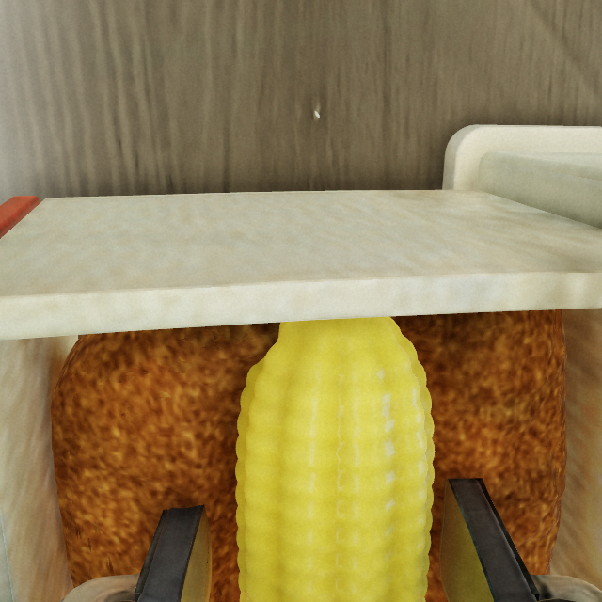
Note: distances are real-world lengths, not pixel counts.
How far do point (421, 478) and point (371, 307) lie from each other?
3.5cm

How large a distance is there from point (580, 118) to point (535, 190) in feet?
0.177

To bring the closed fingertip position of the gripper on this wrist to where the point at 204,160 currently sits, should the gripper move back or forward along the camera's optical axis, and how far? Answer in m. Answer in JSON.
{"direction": "forward", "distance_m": 0.037}

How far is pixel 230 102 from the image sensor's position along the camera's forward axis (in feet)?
0.575

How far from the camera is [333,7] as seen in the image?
17.3 centimetres

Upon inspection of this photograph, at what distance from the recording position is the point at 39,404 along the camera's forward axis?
12.1cm

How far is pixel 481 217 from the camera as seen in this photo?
0.141 meters

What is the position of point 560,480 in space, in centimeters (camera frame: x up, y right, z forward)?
(-3.8, 5.5, 14.8)

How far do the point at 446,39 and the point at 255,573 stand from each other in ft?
0.448

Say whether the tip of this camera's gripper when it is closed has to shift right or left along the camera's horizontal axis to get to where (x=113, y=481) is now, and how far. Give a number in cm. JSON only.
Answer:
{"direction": "left", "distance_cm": 3.8}

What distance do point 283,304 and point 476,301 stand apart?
0.088 ft

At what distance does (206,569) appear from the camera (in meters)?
0.122

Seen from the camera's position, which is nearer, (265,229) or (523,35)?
(265,229)

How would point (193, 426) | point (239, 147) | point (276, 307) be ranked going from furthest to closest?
1. point (239, 147)
2. point (193, 426)
3. point (276, 307)

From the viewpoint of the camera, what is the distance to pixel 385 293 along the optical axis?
0.094 meters

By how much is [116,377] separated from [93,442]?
0.52 inches

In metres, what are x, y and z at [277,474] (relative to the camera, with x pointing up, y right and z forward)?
(-0.027, -0.004, 0.111)

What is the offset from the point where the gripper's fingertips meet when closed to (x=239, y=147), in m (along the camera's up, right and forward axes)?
(0.081, -0.021, 0.038)

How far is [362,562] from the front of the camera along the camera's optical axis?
0.360 feet

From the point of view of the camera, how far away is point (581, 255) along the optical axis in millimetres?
108

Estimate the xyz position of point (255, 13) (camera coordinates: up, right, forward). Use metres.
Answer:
(0.070, -0.011, 0.170)

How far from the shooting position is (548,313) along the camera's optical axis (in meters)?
0.136

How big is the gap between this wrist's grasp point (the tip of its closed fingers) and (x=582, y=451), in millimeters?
58

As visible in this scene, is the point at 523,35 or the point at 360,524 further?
the point at 523,35

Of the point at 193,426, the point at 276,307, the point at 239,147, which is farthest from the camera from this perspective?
the point at 239,147
